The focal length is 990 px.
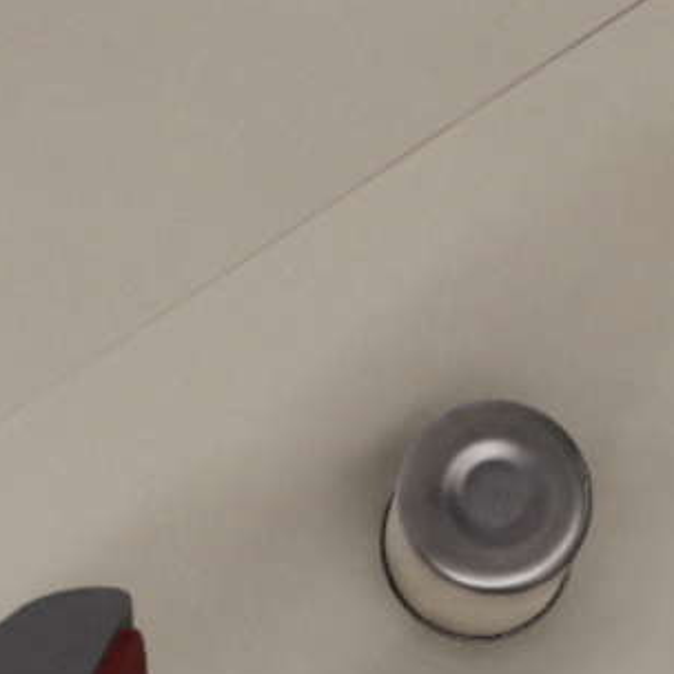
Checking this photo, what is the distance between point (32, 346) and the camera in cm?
34.4

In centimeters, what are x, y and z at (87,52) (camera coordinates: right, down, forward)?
(-9.1, -10.6, 38.0)

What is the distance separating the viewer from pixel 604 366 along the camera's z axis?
0.325 meters

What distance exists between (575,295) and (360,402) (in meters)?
0.082

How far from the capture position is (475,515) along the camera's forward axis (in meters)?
0.232

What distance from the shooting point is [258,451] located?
32.6 cm

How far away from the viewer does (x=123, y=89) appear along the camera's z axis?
374mm

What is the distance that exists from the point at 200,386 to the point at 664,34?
0.218 meters

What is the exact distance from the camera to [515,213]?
0.346 metres

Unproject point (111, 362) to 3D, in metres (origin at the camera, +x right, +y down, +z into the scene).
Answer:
(-0.073, 0.008, 0.340)

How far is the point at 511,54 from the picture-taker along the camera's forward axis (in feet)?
1.205

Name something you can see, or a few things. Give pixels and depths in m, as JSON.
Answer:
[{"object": "silver cup", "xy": [468, 550], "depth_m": 0.228}]

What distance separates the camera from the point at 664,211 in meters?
0.341

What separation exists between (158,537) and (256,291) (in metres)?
0.086
